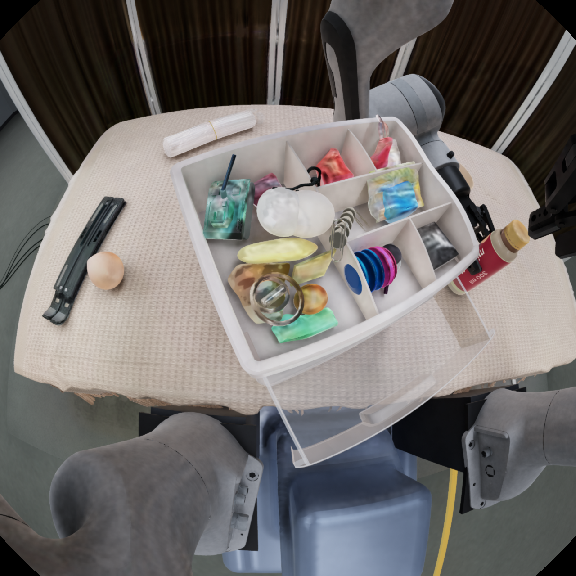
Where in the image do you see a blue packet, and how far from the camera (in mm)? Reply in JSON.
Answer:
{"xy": [390, 205], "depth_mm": 195}

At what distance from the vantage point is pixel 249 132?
1.757 feet

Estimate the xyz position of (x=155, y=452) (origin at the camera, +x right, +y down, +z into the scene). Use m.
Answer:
(-0.100, 0.124, 0.152)

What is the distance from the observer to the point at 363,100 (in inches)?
9.60

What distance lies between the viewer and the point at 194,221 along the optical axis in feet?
0.502

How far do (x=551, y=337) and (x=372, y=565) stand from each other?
587 millimetres

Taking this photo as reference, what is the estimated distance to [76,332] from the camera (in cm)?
34.1

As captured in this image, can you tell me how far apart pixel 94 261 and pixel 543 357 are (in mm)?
867

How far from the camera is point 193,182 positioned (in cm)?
17.6

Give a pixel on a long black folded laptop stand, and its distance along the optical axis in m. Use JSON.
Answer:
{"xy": [83, 247], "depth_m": 0.386}

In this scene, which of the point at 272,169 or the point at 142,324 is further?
the point at 142,324

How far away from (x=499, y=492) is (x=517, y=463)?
66mm

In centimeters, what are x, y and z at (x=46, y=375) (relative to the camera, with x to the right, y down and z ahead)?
(-42.9, 15.6, 30.6)

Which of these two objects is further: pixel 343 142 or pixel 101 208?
pixel 101 208

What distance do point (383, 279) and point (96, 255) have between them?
1.299 feet

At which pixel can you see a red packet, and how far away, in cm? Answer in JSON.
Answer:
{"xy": [382, 151], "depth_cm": 18.6}

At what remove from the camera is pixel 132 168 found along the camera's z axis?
0.489 meters

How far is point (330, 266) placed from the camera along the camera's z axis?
0.638ft

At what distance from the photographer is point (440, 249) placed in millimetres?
196

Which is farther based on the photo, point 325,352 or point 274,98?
point 274,98
